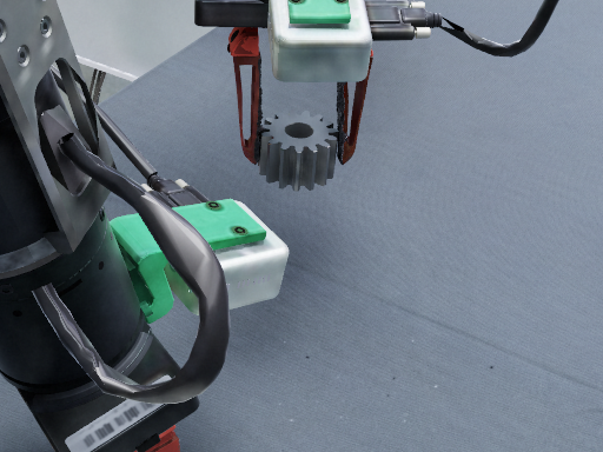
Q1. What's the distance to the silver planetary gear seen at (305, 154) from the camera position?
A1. approximately 20.9 inches

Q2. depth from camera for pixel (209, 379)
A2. approximately 12.3 inches

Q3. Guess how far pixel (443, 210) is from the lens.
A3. approximately 26.0 inches

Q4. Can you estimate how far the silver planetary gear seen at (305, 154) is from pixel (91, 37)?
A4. approximately 52.2 inches

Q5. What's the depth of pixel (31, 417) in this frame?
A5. approximately 19.9 inches

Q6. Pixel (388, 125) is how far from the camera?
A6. approximately 29.2 inches

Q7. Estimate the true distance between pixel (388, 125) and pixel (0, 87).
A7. approximately 19.5 inches

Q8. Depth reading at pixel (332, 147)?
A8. approximately 21.2 inches

